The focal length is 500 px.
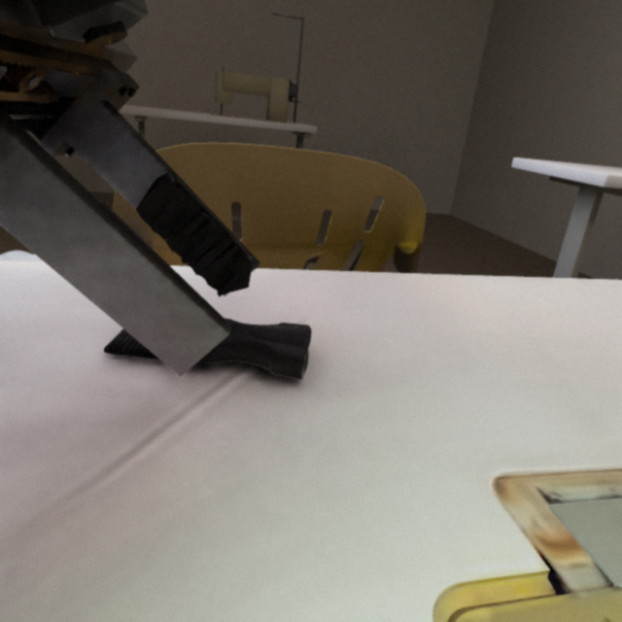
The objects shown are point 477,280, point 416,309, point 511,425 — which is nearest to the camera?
point 511,425

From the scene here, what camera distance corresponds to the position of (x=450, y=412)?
156mm

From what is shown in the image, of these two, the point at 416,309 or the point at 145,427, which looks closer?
the point at 145,427

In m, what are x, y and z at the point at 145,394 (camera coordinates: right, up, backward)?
(-0.049, -0.025, -0.148)

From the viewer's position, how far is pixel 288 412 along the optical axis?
0.482 ft

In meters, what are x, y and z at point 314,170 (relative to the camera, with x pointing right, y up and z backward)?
(0.004, 0.176, -0.625)

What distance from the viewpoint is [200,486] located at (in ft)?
0.378

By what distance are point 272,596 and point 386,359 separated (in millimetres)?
107

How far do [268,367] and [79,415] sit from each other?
5.8 centimetres

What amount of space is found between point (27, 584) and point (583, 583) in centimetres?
10.6

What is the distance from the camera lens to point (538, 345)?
0.214 metres

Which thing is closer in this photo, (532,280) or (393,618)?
(393,618)

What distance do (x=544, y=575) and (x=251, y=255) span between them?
0.468 ft

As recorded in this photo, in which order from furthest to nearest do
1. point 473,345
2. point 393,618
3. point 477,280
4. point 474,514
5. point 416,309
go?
point 477,280, point 416,309, point 473,345, point 474,514, point 393,618

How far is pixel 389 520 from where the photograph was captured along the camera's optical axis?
0.366ft

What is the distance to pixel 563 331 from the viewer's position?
23.2 centimetres

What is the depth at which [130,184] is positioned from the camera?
0.188m

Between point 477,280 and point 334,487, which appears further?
point 477,280

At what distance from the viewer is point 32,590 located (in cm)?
8.7

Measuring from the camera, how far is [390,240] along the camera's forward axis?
68.5 cm

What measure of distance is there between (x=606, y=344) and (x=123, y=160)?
0.712 feet

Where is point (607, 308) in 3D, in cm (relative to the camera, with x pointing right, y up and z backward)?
(16.2, 0.1, -27.2)

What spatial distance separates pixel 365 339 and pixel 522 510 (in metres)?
0.094
